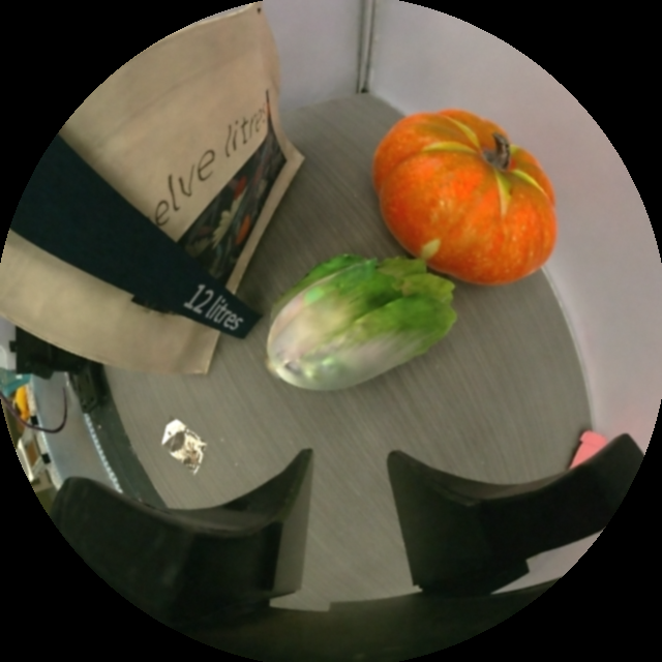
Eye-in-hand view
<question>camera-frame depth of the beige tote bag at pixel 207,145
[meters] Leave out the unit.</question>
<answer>0.078</answer>
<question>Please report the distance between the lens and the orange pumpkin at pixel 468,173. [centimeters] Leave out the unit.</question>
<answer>13.6</answer>
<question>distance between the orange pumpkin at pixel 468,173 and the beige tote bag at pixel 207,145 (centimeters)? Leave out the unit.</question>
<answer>18.7</answer>
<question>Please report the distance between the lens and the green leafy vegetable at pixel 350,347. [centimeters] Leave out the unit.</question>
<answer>15.9</answer>
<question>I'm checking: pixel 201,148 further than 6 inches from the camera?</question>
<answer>no</answer>
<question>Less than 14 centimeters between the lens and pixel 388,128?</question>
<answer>no</answer>
